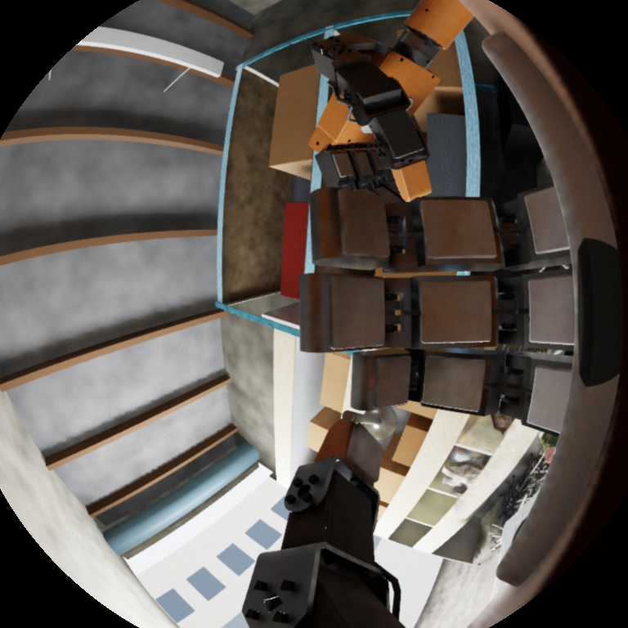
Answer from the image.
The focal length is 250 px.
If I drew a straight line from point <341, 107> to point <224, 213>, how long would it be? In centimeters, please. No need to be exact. Roughly 92 cm.
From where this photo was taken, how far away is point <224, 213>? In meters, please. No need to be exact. 0.98 m.
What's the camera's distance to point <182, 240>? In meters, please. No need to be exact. It's roughly 1.65 m from the lens.
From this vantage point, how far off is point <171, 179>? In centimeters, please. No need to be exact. Around 140 cm.
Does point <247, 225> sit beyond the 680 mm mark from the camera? Yes.
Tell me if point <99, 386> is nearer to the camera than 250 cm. Yes.
